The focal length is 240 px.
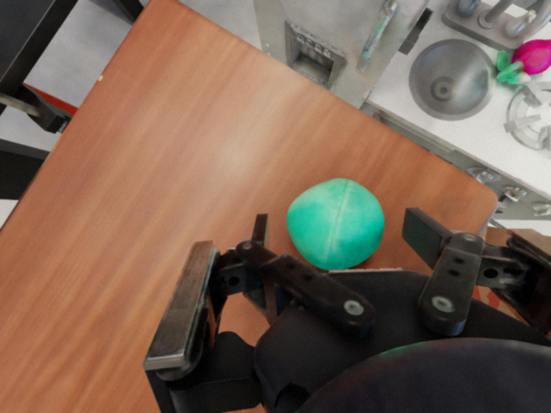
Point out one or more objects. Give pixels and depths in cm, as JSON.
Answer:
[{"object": "green plushy", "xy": [351, 228], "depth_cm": 13.8}, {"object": "pink plush beet", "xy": [531, 53], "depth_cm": 43.9}]

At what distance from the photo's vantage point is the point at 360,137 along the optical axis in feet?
0.655

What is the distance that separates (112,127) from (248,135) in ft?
0.394

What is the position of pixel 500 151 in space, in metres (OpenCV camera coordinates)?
(0.435, -0.106, 0.471)

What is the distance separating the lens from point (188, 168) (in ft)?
0.681

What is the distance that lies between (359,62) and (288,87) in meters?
0.231

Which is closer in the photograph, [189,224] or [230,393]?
[230,393]

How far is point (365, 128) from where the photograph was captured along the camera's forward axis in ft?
0.655

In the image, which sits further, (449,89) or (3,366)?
(449,89)

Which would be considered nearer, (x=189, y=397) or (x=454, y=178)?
(x=189, y=397)

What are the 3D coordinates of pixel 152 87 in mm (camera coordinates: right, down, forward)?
(-107, -104, 212)

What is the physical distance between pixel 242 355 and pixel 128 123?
0.217m

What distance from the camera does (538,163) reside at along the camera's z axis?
1.528 ft

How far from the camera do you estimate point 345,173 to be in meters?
0.199

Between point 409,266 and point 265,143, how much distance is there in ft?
0.502

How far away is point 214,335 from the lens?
0.098 meters

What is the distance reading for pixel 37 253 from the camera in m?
0.213

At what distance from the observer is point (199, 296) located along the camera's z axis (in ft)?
0.264
